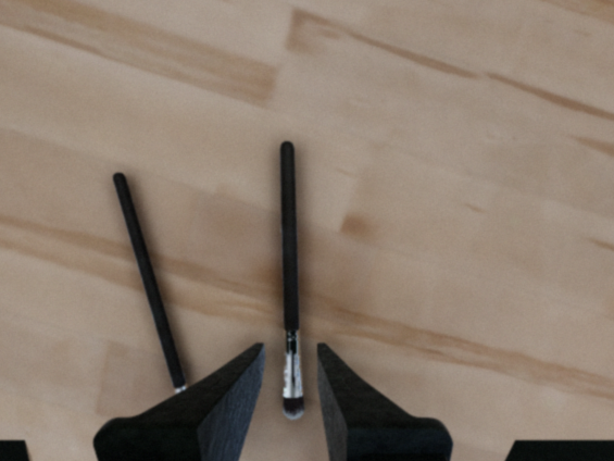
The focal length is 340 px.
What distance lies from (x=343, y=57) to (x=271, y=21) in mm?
35

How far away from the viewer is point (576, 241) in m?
0.159

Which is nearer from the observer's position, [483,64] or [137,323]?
[483,64]

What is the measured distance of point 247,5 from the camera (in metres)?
0.151

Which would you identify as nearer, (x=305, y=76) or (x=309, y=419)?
(x=305, y=76)

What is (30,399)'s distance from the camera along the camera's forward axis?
0.591 ft

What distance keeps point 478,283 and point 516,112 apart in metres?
0.080

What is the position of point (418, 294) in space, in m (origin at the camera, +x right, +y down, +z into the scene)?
(0.055, 0.032, 0.165)

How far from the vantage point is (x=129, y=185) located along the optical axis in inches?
6.42

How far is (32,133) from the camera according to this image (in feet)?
0.530

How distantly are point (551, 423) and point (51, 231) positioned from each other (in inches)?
10.69

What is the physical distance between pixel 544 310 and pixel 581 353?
0.031 m

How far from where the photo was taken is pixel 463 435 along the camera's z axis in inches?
6.87

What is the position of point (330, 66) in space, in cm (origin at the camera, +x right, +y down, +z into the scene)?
(1.1, -7.3, 15.3)

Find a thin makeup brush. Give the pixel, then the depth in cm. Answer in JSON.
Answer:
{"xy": [146, 274], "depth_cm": 16.2}

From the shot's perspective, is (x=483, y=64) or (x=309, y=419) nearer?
(x=483, y=64)

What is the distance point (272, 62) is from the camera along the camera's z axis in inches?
6.04

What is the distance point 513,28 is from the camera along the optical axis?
0.485 ft
